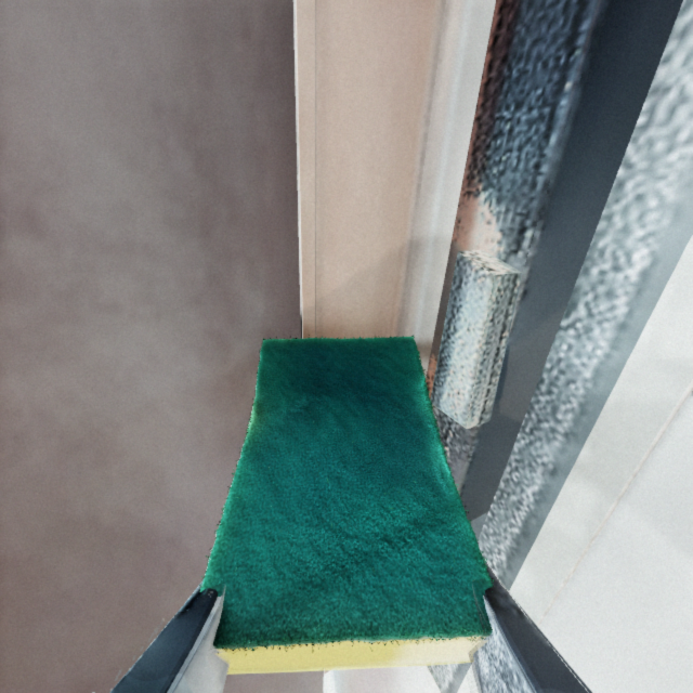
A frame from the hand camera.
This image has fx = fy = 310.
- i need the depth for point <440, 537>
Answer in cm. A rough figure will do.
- 8 cm
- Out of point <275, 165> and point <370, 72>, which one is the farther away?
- point <275, 165>
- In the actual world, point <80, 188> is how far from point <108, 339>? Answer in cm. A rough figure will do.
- 6 cm
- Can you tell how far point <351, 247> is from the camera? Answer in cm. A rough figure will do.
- 14 cm
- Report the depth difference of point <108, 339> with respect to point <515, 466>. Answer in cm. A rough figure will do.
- 3 cm
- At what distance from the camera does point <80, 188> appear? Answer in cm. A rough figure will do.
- 12 cm
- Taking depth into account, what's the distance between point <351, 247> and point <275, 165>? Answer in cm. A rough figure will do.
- 5 cm
